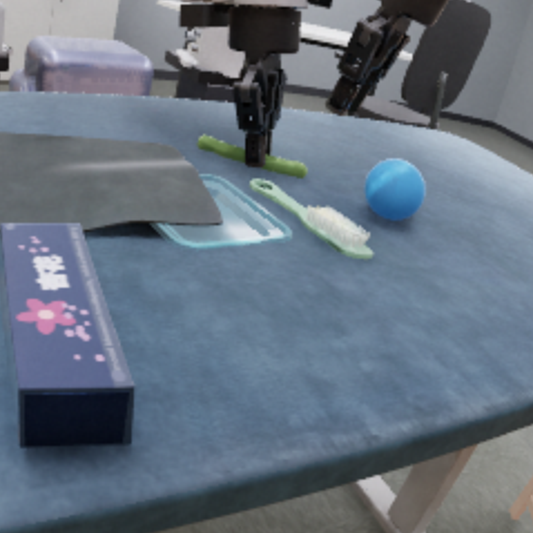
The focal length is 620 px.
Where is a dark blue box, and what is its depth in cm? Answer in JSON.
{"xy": [68, 326], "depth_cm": 28.6}
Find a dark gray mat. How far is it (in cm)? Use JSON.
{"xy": [76, 192], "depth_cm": 48.7}
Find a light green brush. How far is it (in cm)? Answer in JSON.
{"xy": [320, 217], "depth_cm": 52.6}
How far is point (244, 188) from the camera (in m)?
0.59
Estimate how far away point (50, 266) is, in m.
0.33
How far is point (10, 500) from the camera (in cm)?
23.7
